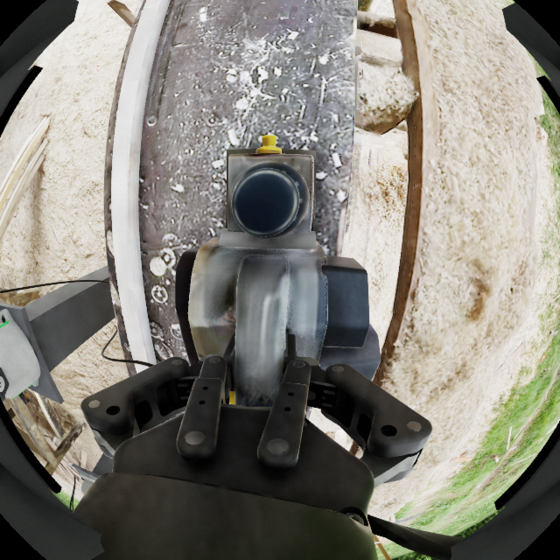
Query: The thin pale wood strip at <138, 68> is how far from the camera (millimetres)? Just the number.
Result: 175
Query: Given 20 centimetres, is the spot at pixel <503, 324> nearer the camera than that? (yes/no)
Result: no
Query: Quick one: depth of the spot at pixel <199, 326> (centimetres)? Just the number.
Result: 17.3
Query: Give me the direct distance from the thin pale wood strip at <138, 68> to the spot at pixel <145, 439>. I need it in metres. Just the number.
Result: 0.326
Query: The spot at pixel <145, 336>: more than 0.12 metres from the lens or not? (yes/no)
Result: yes
